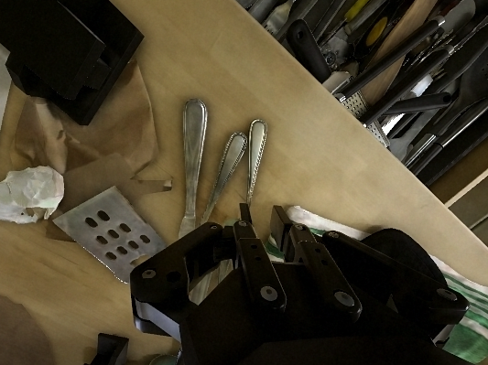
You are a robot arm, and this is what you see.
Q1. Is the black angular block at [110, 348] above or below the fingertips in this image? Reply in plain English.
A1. The black angular block at [110, 348] appears below the fingertips in the image.

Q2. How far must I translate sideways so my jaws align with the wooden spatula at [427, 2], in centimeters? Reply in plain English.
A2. 23.5 centimeters to the right to line up with the wooden spatula at [427, 2].

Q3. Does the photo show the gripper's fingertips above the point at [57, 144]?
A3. No.

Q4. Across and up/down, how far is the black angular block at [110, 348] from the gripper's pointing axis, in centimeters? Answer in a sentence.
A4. The sideways and vertical offset from the gripper's axis to the black angular block at [110, 348] is 20.6 centimeters to the left and 25.4 centimeters down.

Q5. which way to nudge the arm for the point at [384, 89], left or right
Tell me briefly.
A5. Right, as far as I can tell.

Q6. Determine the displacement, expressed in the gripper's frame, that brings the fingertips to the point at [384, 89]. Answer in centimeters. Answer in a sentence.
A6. In the end effector's own frame, reaching the point at [384, 89] takes a move of 21.5 centimeters to the right, 12.4 centimeters up and 20.0 centimeters forward.

